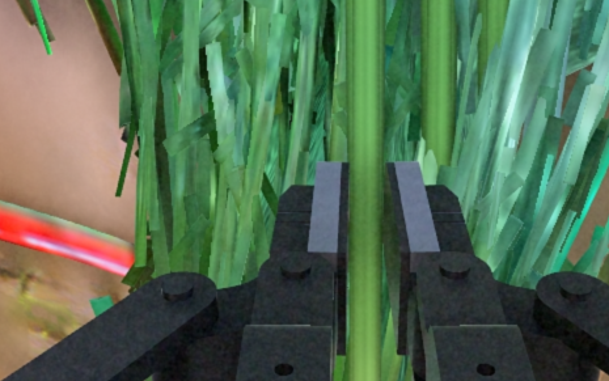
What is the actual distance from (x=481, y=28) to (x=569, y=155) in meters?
0.035

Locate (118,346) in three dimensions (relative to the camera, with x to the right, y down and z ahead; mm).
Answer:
(-26, 22, 129)

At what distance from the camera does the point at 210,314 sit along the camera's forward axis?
0.454ft

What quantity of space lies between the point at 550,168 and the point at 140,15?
0.103m

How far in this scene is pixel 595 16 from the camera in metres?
0.200

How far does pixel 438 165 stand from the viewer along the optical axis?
203mm

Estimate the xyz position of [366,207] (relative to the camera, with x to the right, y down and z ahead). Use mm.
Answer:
(13, 4, 188)

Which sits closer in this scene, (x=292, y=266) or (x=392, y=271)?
(x=292, y=266)

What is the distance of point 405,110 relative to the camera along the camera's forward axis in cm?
20.5

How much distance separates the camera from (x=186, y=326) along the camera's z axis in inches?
5.29

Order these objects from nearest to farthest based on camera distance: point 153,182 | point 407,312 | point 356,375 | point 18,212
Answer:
point 407,312
point 356,375
point 153,182
point 18,212

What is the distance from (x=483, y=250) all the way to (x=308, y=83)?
5.5cm

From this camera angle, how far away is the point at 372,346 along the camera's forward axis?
191 mm

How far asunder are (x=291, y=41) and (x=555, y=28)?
0.061 m

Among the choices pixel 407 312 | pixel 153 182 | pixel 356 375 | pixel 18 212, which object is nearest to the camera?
pixel 407 312

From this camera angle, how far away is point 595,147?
0.657 feet

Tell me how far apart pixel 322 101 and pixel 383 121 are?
0.035 metres

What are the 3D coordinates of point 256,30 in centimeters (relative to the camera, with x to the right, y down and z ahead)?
(-1.1, -3.7, 21.0)

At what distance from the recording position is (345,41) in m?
0.195

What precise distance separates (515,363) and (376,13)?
0.093m

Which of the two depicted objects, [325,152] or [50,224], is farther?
[50,224]

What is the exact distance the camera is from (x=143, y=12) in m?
0.214
